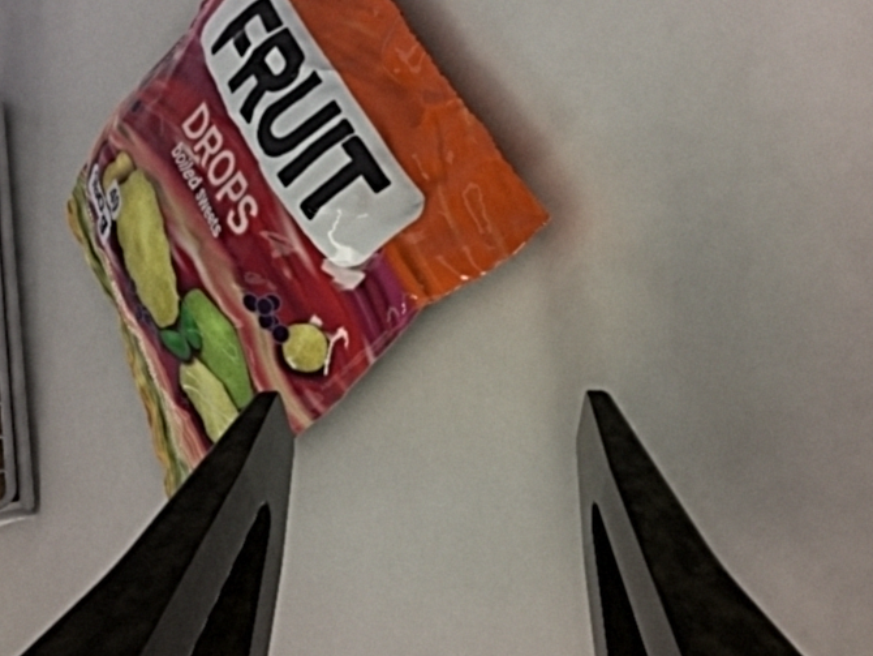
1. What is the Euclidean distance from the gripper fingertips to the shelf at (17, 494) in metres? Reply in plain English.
0.270 m, roughly.
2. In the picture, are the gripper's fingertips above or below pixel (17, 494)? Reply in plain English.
The gripper's fingertips appear above pixel (17, 494) in the picture.
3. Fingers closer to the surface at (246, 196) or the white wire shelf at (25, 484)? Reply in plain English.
My pick is the surface at (246, 196).
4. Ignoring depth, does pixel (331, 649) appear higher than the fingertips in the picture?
No.
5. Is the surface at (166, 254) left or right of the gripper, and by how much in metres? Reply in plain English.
0.079 m to the left.
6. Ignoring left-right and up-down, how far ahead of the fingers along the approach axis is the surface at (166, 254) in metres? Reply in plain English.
It's 0.084 m.
